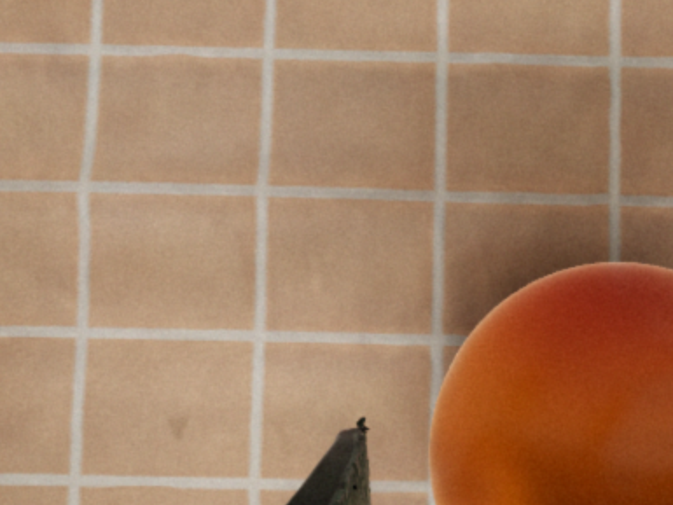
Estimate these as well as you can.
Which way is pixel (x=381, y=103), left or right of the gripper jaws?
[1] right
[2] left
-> [2] left
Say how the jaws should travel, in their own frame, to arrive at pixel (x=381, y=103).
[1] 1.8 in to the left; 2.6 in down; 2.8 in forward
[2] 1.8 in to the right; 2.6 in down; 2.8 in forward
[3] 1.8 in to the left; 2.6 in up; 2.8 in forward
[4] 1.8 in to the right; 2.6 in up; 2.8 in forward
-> [3] 1.8 in to the left; 2.6 in up; 2.8 in forward
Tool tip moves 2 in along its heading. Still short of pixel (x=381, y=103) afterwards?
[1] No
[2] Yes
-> [2] Yes
